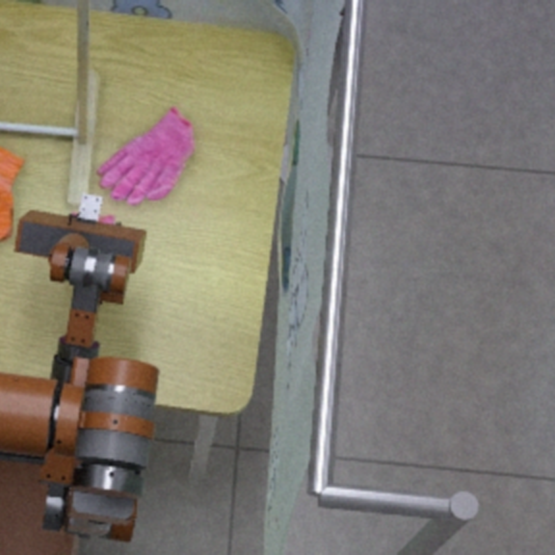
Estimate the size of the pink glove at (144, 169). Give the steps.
Physical span ~ 16.0 cm
Opposite edges: (112, 198), (192, 128)
Span in pixels = sqrt((192 - 112)**2 + (198 - 128)**2) = 106 px
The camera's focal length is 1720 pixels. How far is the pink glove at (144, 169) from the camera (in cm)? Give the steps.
Distance from the camera = focal length * physical span / span in pixels = 1720 * 16.0 / 106 = 259.6 cm
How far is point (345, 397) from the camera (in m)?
3.18
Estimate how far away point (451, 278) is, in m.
3.25
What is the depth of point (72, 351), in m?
2.06
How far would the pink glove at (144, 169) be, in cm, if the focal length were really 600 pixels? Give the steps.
Distance from the camera = focal length * physical span / span in pixels = 600 * 16.0 / 106 = 90.6 cm
